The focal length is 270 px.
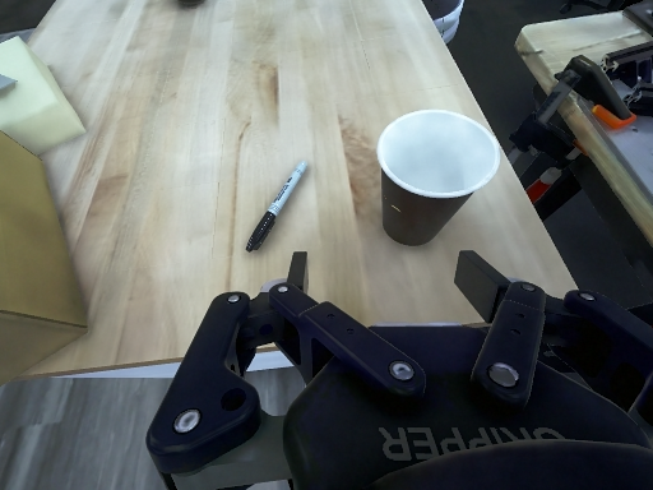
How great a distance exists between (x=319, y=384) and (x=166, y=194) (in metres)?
0.361

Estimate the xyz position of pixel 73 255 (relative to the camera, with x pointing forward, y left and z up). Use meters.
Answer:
(0.320, 0.300, -0.013)

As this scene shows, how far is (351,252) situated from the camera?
0.291m

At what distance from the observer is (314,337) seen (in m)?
0.085

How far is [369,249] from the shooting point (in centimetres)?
29.0

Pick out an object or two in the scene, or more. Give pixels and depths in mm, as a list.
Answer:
- marker pen [276, 203]: 313 mm
- dark brown paper cup [447, 157]: 249 mm

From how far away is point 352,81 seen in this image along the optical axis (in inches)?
16.51

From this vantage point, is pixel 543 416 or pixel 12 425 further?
pixel 12 425

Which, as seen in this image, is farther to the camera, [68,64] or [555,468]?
[68,64]

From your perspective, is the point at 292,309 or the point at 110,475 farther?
the point at 110,475

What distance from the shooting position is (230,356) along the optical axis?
3.27 inches

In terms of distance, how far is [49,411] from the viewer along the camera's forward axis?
1.059 meters

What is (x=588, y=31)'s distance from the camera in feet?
1.394

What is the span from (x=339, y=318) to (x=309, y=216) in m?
0.239

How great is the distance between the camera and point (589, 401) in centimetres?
6.6

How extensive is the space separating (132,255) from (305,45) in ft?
1.445

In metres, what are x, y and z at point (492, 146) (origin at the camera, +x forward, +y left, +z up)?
(0.202, -0.125, 0.074)

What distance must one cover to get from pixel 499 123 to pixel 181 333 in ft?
6.076
